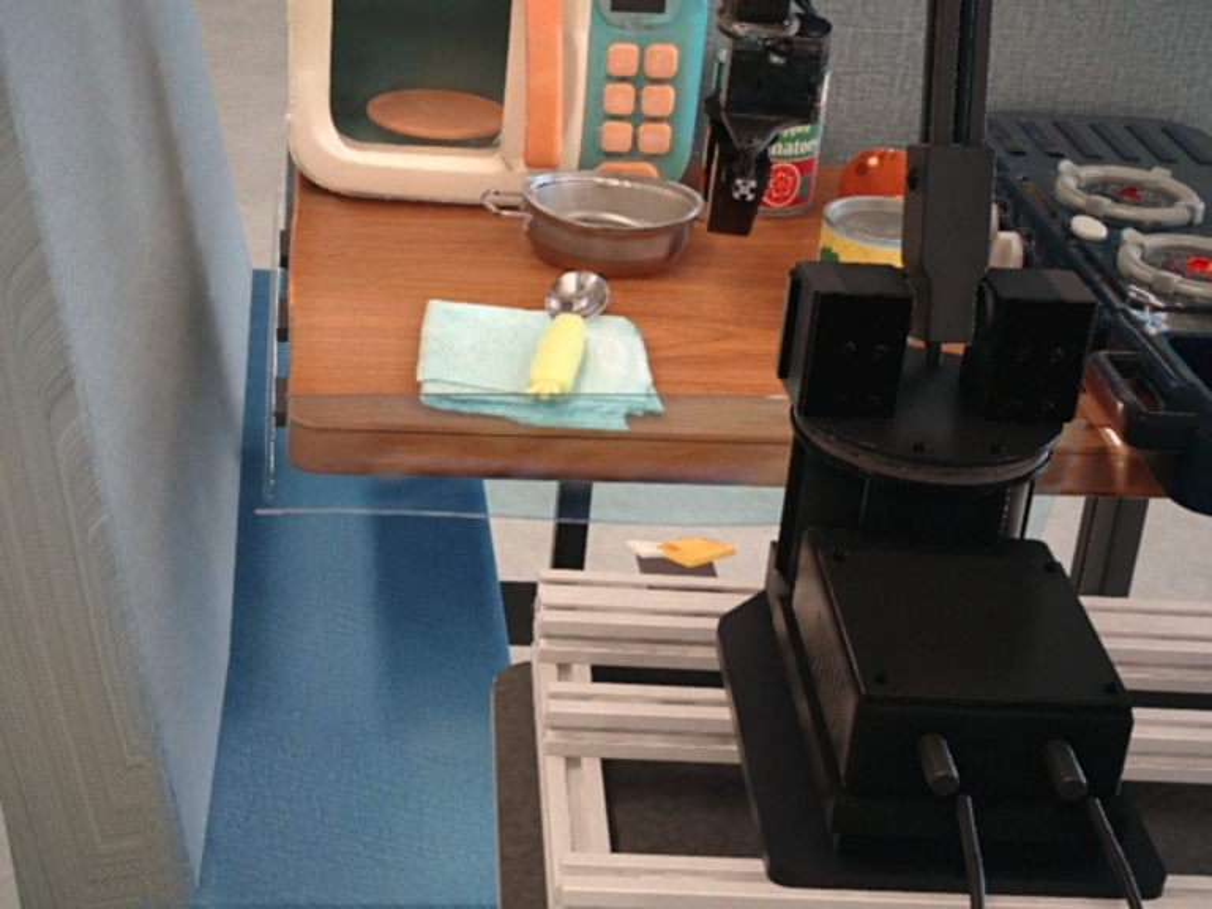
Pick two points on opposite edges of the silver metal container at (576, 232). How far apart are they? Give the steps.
Real size ≈ 10.9 cm
Edges: (490, 210), (692, 231)
Size in pixels = √((692 - 490)² + (231 - 210)²) = 203 px
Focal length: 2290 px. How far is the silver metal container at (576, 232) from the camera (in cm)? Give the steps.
Depth = focal length × real size / size in pixels = 2290 × 10.9 / 203 = 123.0 cm
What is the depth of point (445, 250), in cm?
123.0
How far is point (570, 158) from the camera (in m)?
1.29
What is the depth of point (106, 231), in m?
1.04
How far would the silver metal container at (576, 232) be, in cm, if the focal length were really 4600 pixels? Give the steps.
Depth = focal length × real size / size in pixels = 4600 × 10.9 / 203 = 247.0 cm
